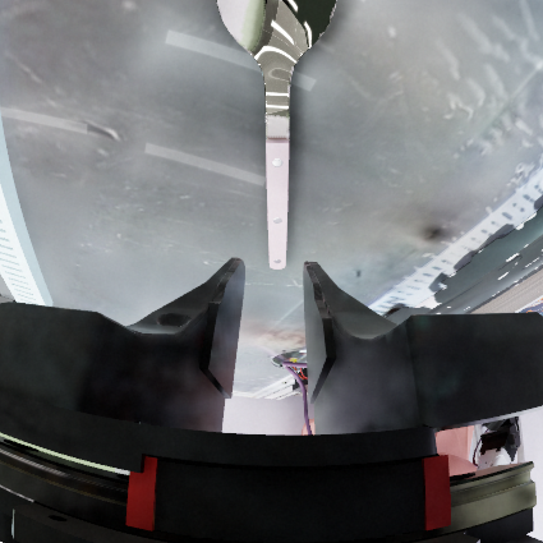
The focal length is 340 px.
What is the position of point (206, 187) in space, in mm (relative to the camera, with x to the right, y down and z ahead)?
(-38, -49, 190)

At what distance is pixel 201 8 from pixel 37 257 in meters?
0.258

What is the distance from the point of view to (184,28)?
0.110 metres

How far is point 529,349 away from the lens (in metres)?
0.032

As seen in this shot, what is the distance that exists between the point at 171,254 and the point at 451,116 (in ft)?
0.689

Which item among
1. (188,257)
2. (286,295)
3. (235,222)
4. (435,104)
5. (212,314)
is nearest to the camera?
(212,314)

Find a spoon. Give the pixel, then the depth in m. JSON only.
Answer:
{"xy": [272, 24], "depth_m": 0.108}

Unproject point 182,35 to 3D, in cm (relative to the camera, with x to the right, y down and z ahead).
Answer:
(-3.8, -9.8, 11.3)

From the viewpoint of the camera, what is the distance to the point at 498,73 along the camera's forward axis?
116 millimetres

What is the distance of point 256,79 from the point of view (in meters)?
0.133

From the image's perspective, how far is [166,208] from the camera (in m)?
0.206

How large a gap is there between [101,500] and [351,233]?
21.5 cm

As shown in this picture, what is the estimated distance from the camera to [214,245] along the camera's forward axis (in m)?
0.239

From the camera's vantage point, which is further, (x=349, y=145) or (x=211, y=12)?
(x=349, y=145)

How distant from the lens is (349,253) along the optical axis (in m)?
0.245

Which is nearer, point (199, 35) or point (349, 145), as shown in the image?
point (199, 35)

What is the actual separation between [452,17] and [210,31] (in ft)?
0.337

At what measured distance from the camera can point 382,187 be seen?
0.187 m
